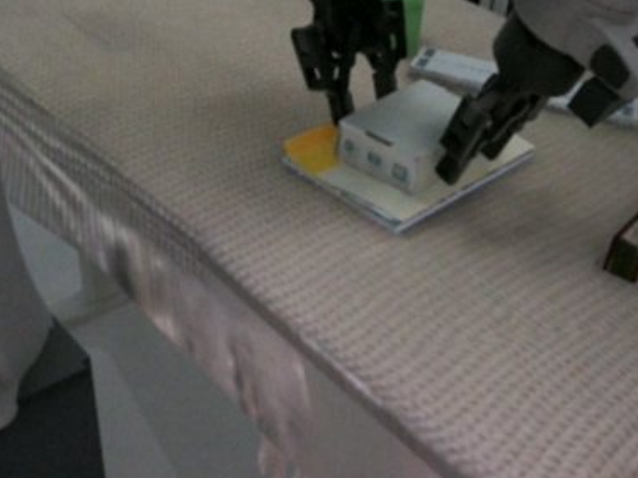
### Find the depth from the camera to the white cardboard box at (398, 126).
About 77.9 cm.

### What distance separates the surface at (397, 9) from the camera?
It's roughly 83.8 cm from the lens.

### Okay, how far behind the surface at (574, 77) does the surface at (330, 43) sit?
About 13.9 cm further away.

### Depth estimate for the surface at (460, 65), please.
About 97.3 cm.

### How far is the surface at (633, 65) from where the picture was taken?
Estimated at 60.1 cm.

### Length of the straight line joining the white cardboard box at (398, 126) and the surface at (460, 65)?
About 23.3 cm, straight-line.

